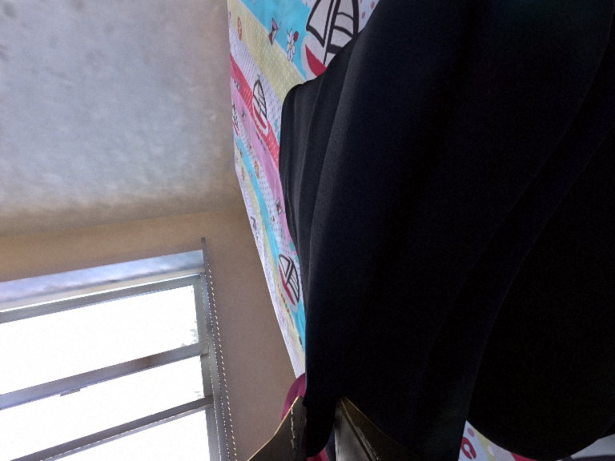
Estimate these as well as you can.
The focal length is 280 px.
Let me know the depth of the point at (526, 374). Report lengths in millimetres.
Roughly 133 millimetres from the viewpoint.

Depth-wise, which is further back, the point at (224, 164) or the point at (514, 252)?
That would be the point at (224, 164).

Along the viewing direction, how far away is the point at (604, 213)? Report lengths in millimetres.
Close to 107 millimetres.

